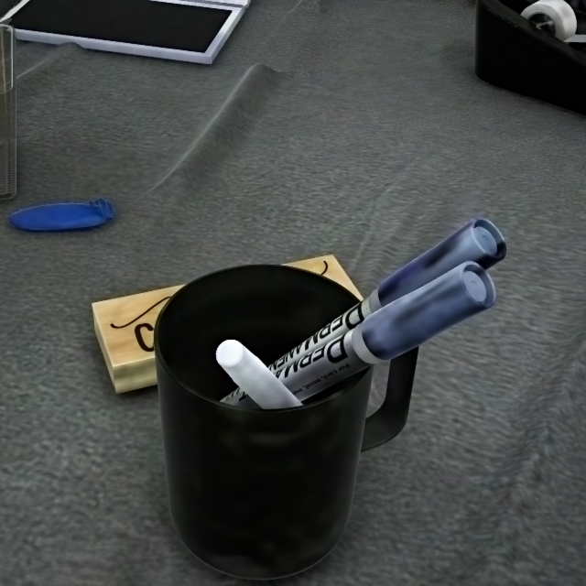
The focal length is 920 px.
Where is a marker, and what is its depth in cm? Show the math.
Pixel: (362, 345)
Endpoints: (375, 312), (398, 356)
Apparent size = √((398 − 375)² + (356 − 312)²) = 50 px
Real size ≈ 1.6 cm
Depth = focal length × real size / apparent size = 920 × 1.6 / 50 = 29.4 cm
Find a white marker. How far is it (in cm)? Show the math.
Pixel: (244, 361)
Endpoints: (244, 391), (267, 368)
Apparent size = √((267 − 244)² + (391 − 368)²) = 33 px
Real size ≈ 1.0 cm
Depth = focal length × real size / apparent size = 920 × 1.0 / 33 = 27.9 cm
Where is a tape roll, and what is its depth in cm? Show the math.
Pixel: (563, 18)
Endpoints: (531, 4), (576, 28)
Apparent size = √((576 − 531)² + (28 − 4)²) = 51 px
Real size ≈ 4.0 cm
Depth = focal length × real size / apparent size = 920 × 4.0 / 51 = 72.2 cm
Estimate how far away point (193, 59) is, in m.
0.744
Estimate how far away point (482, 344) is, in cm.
49.7
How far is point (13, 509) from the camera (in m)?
0.400
